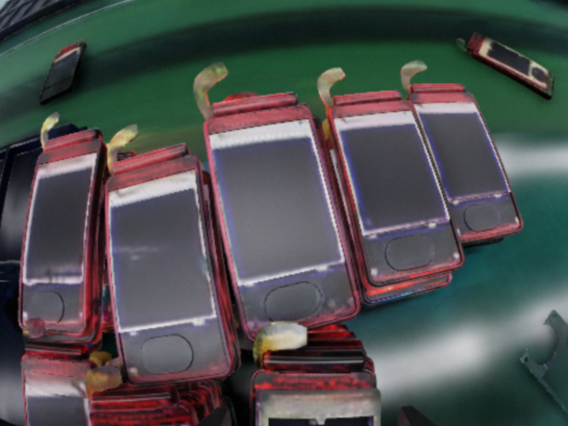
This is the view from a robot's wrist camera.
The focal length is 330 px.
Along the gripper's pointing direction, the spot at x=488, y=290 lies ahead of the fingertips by 0.10 m.
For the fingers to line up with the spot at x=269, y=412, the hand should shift 0.02 m left.
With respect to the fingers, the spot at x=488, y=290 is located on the right.
